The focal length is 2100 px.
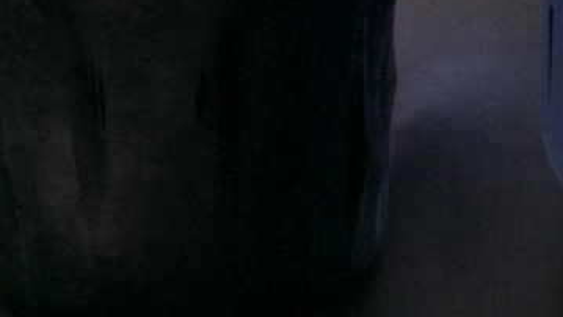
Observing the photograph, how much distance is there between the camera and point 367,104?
0.833 metres

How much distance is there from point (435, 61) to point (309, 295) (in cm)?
21.4

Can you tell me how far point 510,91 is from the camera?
100.0cm

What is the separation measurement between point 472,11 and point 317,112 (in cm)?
27.9

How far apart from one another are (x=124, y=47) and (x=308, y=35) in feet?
0.239

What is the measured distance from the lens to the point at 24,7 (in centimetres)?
74.2

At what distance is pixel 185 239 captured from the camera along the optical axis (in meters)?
0.810

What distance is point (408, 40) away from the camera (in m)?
1.049

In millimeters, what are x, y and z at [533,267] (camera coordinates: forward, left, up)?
(876, -105, -45)

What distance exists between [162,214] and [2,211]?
74 millimetres

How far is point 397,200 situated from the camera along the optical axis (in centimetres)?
92.5

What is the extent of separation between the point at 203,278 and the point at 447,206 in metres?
0.144

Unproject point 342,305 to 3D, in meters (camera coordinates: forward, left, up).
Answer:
(0.861, -0.025, -0.060)

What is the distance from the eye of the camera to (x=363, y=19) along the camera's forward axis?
0.811 m

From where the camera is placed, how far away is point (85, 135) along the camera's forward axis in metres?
0.786

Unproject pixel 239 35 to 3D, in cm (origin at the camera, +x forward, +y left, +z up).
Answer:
(76.0, 1.5, 4.5)

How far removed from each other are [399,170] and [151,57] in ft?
0.721

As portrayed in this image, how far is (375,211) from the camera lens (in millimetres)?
875
